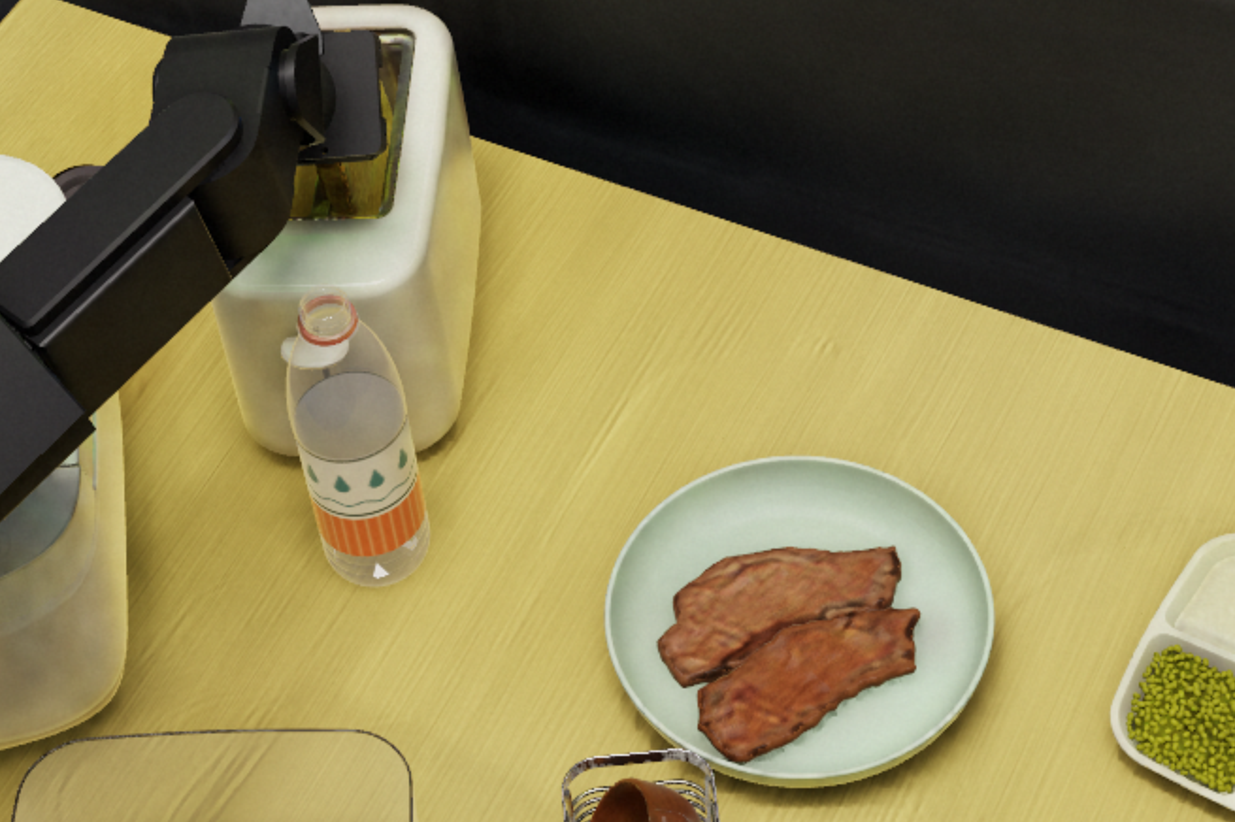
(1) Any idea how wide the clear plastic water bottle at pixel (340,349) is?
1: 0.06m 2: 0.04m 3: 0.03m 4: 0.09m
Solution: 1
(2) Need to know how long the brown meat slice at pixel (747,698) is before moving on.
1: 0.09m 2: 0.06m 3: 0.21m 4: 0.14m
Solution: 4
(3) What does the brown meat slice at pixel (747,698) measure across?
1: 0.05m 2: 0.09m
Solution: 1
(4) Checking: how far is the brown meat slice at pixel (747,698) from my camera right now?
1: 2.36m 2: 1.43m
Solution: 2
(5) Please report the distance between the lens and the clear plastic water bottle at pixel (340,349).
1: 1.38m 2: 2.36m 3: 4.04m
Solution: 1
